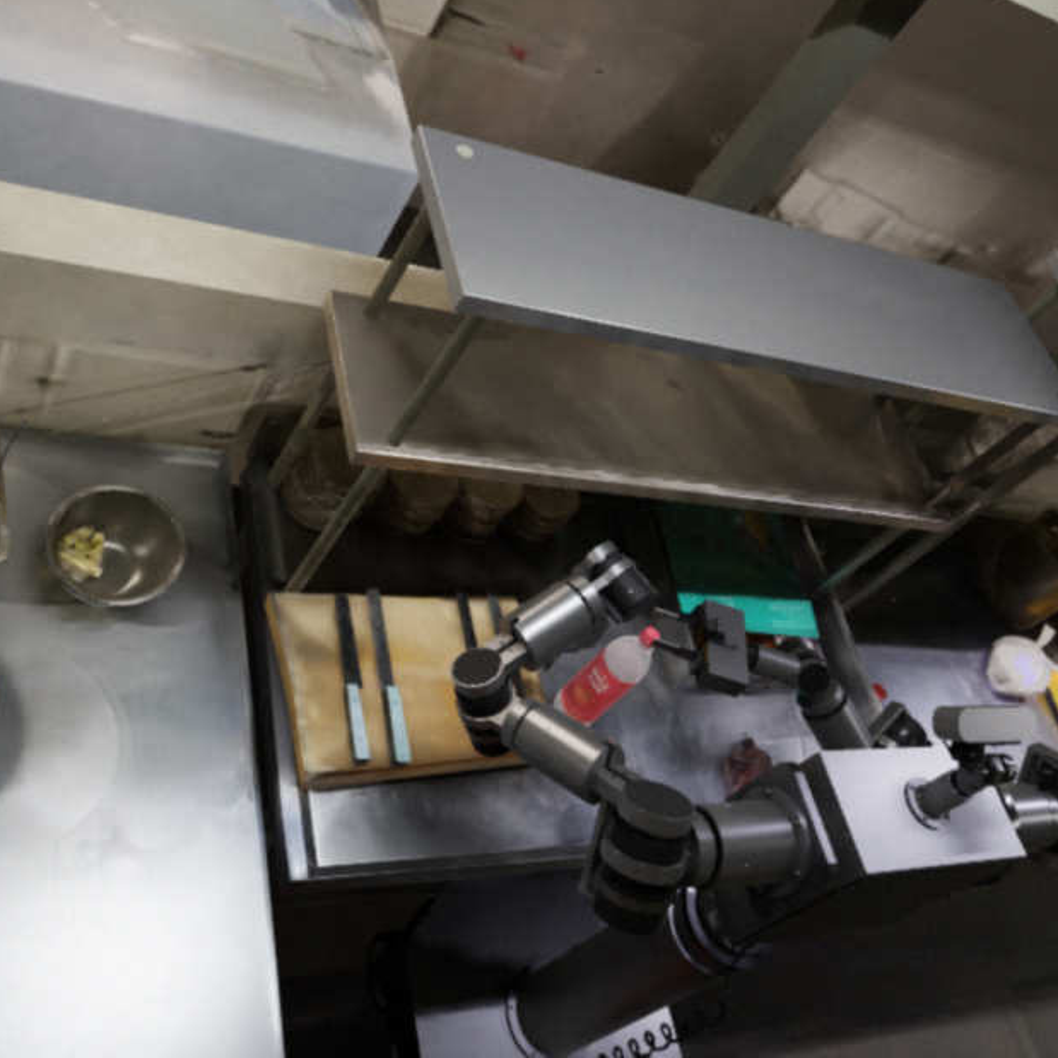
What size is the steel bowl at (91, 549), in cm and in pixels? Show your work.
Real size ≈ 20.9 cm
Edges: (44, 546), (186, 546)
Size in the image = 186 - 44 = 142 px
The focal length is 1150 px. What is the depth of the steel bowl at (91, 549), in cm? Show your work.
Depth = focal length · real size / size in the image = 1150 · 20.9 / 142 = 169.3 cm
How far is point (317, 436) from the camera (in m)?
2.01
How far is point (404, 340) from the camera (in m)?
1.77
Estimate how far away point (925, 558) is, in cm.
298.3
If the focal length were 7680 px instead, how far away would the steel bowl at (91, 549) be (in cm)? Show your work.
Depth = focal length · real size / size in the image = 7680 · 20.9 / 142 = 1130.4 cm
